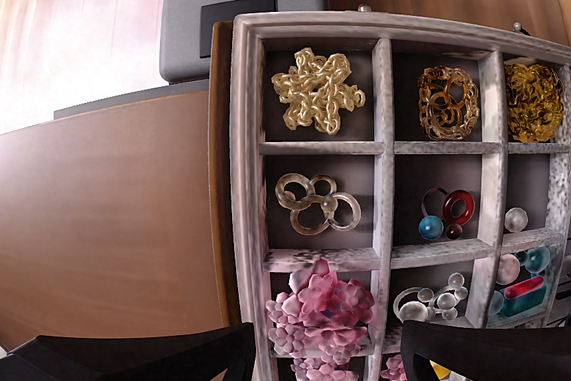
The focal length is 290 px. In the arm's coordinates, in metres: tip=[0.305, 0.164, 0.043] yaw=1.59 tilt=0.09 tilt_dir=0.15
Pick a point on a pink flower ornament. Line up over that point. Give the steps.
Pink flower ornament: at (305, 322)
Spot straight below the gripper: (327, 326)
Offset right in the picture ≈ -0.008 m
Offset up in the picture ≈ 0.000 m
Picture right, in the arm's axes = (cos(yaw), sin(yaw)) = (cos(1.59), sin(1.59)) = (-0.019, 1.000)
Picture up, in the arm's axes = (-sin(yaw), cos(yaw)) = (-1.000, -0.019)
Move = offset right × picture right + offset up × picture up = -0.008 × (-0.019, 1.000) + 0.000 × (-1.000, -0.019) = (0.000, -0.008) m
Goal = tip + move = (0.305, 0.164) + (0.000, -0.008) = (0.305, 0.156) m
Length of the move = √(0.000² + (-0.008)²) = 0.008 m
Lined up already (within 0.02 m)? 0.008 < 0.02, so yes
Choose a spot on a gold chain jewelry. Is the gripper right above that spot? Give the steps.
Gold chain jewelry: at (318, 105)
Spot straight below the gripper: (327, 326)
Offset right in the picture ≈ -0.002 m
Offset up in the picture ≈ 0.084 m
Picture right, in the arm's axes = (cos(yaw), sin(yaw)) = (cos(1.59), sin(1.59)) = (-0.019, 1.000)
Picture up, in the arm's axes = (-sin(yaw), cos(yaw)) = (-1.000, -0.019)
Move = offset right × picture right + offset up × picture up = -0.002 × (-0.019, 1.000) + 0.084 × (-1.000, -0.019) = (-0.084, -0.004) m
Goal = tip + move = (0.305, 0.164) + (-0.084, -0.004) = (0.221, 0.160) m
Length of the move = √((-0.084)² + (-0.004)²) = 0.084 m
Lined up (within 0.02 m)? 0.084 ≥ 0.02, so no
